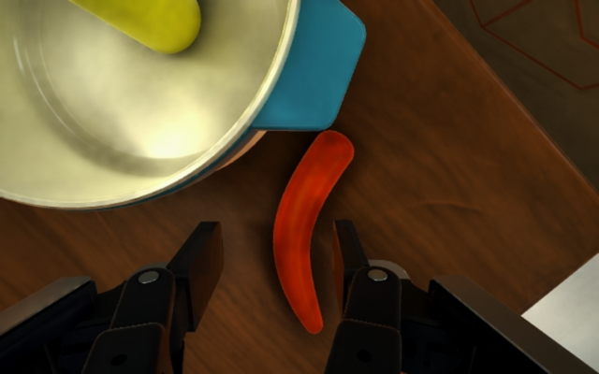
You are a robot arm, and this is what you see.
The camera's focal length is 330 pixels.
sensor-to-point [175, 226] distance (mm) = 144
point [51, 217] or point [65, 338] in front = point [65, 338]
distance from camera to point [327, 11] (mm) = 80
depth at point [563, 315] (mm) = 773
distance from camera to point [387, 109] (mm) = 135
